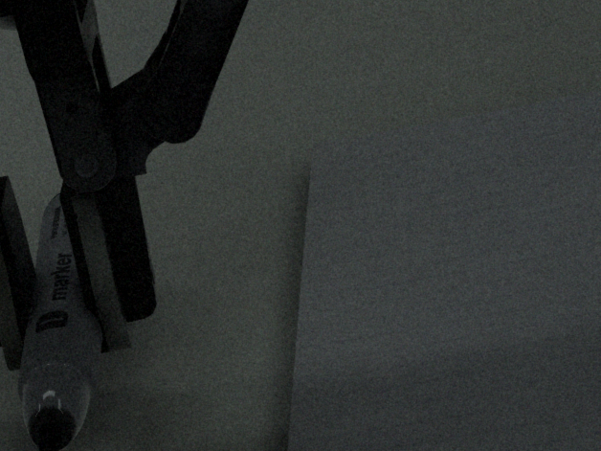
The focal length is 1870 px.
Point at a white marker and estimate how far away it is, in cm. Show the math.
Pixel: (71, 372)
Edge pixels: (27, 323), (102, 334)
Apparent span = √((102 − 27)² + (334 − 323)²) = 76 px
Physical span ≈ 1.6 cm
Distance = focal length × physical span ÷ apparent span = 1870 × 1.6 ÷ 76 = 39.4 cm
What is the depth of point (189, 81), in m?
0.37
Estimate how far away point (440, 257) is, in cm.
42.0
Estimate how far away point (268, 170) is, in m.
0.51
